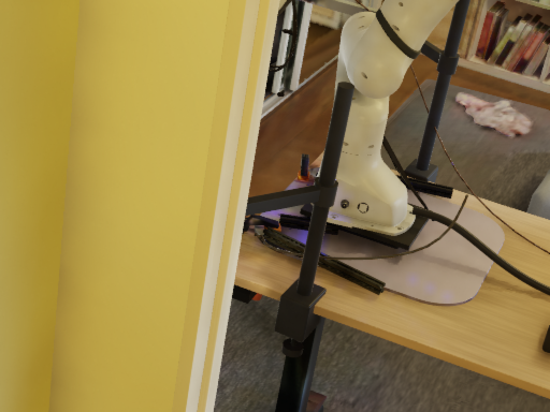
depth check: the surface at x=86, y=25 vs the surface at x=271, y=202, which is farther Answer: That would be the surface at x=271, y=202.
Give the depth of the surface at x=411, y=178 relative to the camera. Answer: 2.61 m from the camera.
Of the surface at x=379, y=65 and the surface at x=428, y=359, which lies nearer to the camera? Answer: The surface at x=379, y=65 is nearer.
